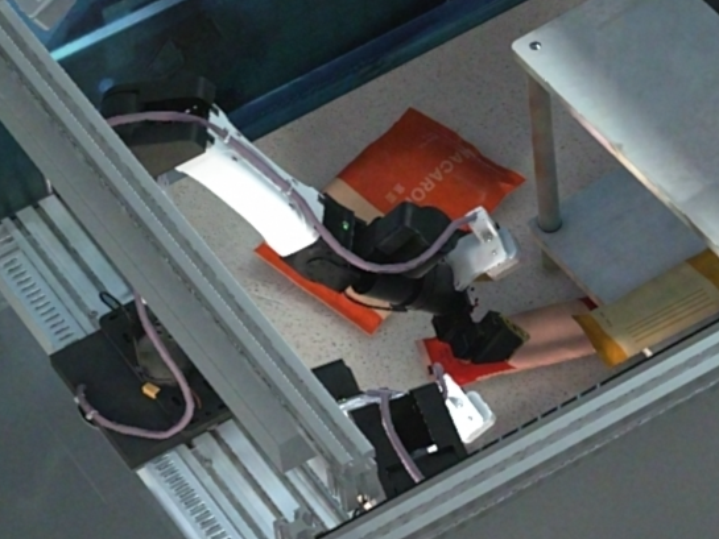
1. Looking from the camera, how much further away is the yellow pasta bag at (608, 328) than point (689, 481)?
Approximately 0.98 m
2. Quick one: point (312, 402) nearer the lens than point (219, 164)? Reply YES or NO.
YES
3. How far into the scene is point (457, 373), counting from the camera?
Approximately 4.41 m
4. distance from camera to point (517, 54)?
Approximately 4.26 m
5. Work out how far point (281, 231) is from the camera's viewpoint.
Approximately 4.22 m
